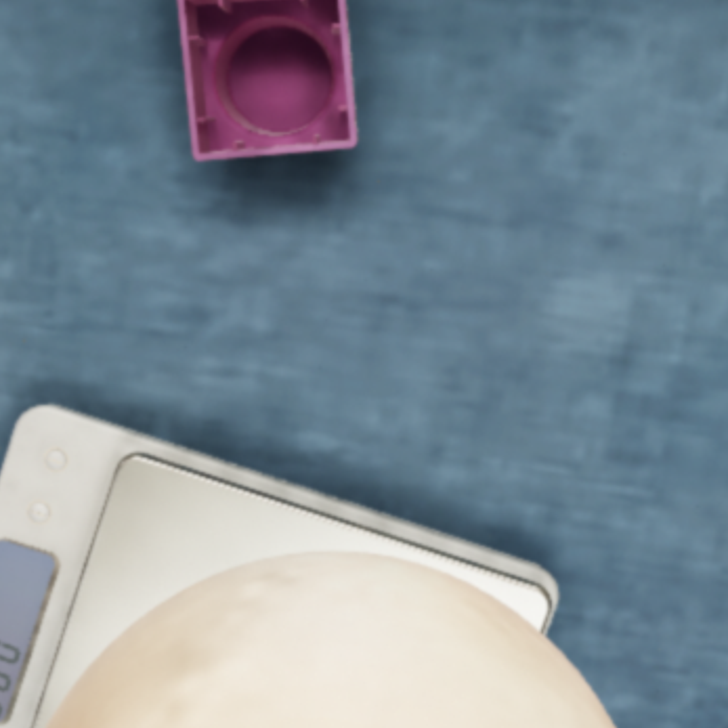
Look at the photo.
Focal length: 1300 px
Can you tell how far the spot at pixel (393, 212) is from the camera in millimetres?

About 283 millimetres.

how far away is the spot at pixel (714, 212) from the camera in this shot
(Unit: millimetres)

About 283 millimetres.

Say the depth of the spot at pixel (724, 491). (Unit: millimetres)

About 294 millimetres.

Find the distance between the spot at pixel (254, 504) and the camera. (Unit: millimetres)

About 278 millimetres.

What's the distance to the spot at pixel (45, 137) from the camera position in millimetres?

About 280 millimetres.

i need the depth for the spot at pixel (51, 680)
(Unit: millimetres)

About 285 millimetres.

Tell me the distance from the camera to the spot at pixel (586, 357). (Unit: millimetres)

About 289 millimetres.

